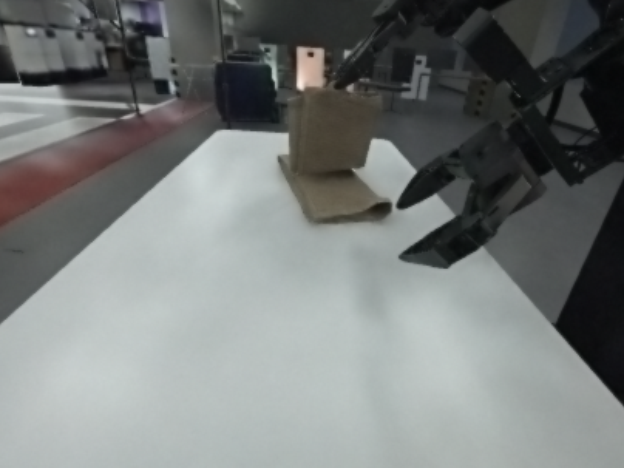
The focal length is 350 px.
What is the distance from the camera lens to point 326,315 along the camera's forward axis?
40.0 centimetres

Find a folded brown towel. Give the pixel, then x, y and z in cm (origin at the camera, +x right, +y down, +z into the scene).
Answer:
[317,158], at (2.6, -15.7, 73.7)

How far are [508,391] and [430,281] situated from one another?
0.578 ft

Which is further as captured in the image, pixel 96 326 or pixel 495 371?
pixel 96 326

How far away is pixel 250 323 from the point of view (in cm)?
38.7

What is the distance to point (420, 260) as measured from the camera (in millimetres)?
332

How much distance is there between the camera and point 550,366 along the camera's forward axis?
1.096 feet

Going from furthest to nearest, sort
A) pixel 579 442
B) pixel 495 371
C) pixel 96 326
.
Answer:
pixel 96 326, pixel 495 371, pixel 579 442

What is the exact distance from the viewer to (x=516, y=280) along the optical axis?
5.977 feet

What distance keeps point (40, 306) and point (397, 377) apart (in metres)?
0.385

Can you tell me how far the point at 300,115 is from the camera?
653 mm

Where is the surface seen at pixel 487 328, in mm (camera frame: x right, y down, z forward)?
(208, 109, 384)

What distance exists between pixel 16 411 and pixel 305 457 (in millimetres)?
230

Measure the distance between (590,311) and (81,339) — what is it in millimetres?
1004

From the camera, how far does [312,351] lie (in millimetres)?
352

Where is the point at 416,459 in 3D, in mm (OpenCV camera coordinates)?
(84, 171, 256)

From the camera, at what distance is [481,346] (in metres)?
0.358
